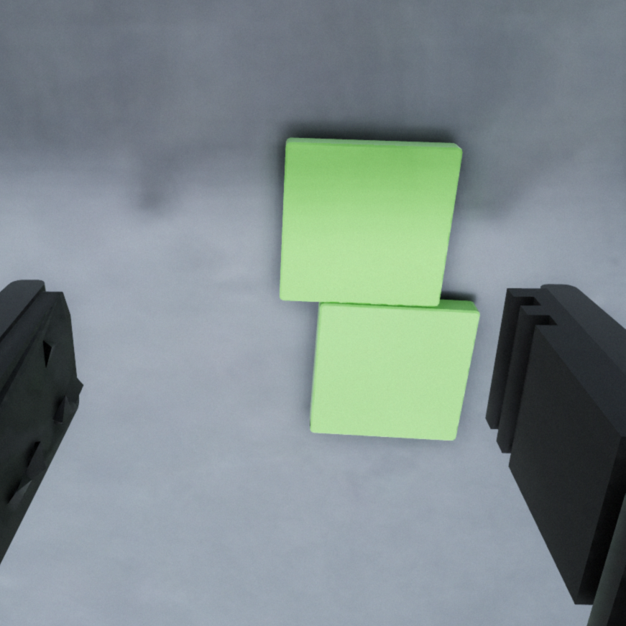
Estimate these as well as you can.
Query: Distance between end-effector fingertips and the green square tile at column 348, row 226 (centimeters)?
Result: 3.6 cm
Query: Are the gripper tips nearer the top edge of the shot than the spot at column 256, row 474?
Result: yes
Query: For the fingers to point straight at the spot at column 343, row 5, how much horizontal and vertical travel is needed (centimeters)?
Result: 0.7 cm to the right, 3.4 cm up
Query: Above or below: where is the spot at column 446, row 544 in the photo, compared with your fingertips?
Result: below
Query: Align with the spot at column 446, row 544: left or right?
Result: right
